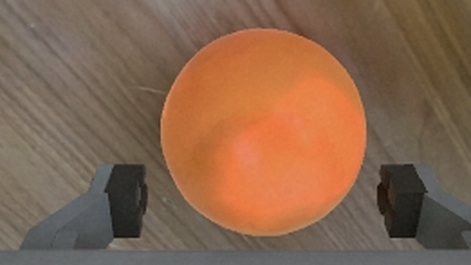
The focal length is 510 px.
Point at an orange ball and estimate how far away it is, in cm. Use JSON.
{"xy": [258, 128], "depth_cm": 15.7}
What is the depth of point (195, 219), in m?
0.26
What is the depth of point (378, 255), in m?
0.12
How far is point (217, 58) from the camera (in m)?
0.17
